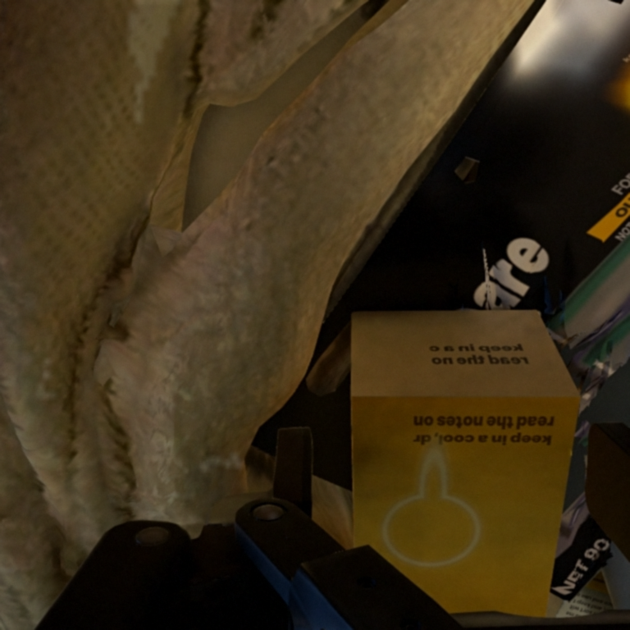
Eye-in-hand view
Distance of point x=33, y=111 from the lens? Answer in a sentence.
Point x=33, y=111 lies at roughly 0.142 metres from the camera.
Distance of point x=381, y=286 from the lens? Answer in a sentence.
Point x=381, y=286 lies at roughly 0.182 metres from the camera.
Distance of point x=619, y=456 from the lens? Answer in a sentence.
Point x=619, y=456 lies at roughly 0.146 metres from the camera.
Distance of point x=396, y=469 from the lens? Answer in a sentence.
Point x=396, y=469 lies at roughly 0.159 metres from the camera.
Distance of point x=283, y=454 from the lens? Answer in a sentence.
Point x=283, y=454 lies at roughly 0.144 metres from the camera.
